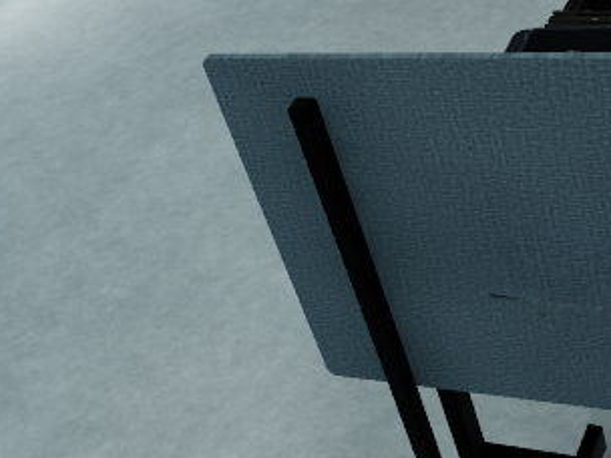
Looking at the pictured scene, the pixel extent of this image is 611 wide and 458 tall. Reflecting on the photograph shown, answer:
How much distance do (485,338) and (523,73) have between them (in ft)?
1.130

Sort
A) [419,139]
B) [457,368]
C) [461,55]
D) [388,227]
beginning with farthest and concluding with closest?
1. [457,368]
2. [388,227]
3. [419,139]
4. [461,55]

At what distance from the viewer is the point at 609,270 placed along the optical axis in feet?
3.660

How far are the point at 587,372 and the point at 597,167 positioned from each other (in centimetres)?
27.0

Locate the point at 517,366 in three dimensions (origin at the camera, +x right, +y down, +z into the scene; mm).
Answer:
(220, 143, 1263)

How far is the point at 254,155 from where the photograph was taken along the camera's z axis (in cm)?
122.5

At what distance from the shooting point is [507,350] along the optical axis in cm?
125.3

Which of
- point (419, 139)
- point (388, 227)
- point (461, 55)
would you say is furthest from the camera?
point (388, 227)

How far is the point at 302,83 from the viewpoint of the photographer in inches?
44.52

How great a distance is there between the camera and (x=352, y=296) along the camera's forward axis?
1.304 m

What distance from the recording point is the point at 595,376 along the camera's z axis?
122.1 centimetres

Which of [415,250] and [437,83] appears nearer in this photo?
[437,83]

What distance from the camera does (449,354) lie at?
4.259 feet

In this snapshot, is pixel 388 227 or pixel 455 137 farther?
pixel 388 227

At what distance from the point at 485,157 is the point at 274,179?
24.0 centimetres

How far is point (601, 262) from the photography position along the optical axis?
111.3cm

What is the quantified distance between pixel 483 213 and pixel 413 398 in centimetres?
29.6

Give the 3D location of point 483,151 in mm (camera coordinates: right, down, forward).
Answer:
(159, -69, 1088)

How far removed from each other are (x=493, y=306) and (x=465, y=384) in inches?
5.44

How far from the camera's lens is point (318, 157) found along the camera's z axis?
1154 mm

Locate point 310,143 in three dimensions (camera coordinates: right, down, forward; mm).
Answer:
(5, -79, 1146)

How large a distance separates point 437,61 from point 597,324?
317mm

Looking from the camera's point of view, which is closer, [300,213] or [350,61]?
[350,61]
